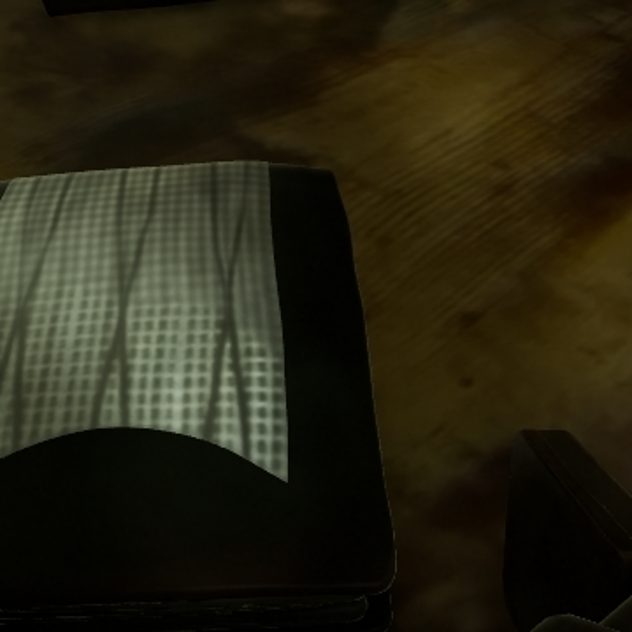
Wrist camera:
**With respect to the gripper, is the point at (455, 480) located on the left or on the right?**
right

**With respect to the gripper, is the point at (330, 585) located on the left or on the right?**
right

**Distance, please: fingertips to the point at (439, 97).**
around 0.201 metres

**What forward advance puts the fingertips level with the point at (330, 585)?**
around 0.017 metres

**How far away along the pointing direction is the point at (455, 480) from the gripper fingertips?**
around 0.063 metres

